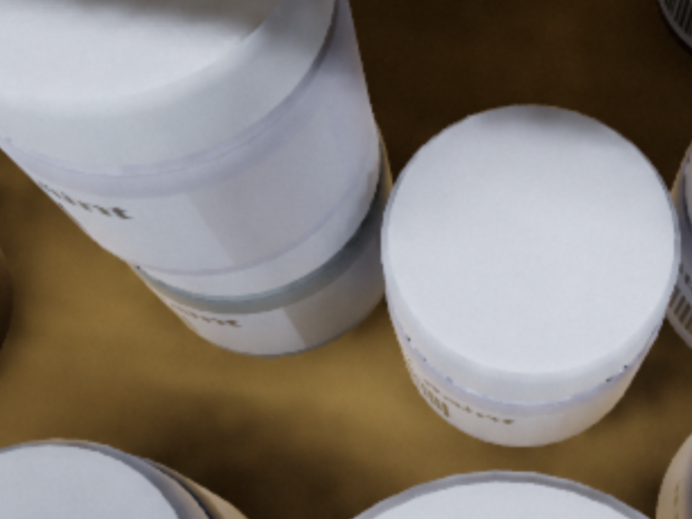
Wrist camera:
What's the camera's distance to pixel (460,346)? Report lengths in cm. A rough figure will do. About 15 centimeters.
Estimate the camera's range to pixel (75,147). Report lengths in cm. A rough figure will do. Roughly 12 centimeters.
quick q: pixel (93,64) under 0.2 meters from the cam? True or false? true
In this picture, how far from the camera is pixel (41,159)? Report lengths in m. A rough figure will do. 0.13 meters.
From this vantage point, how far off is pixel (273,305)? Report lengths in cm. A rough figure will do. Pixel (273,305) sits about 18 centimeters away.
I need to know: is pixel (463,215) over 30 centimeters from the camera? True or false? false
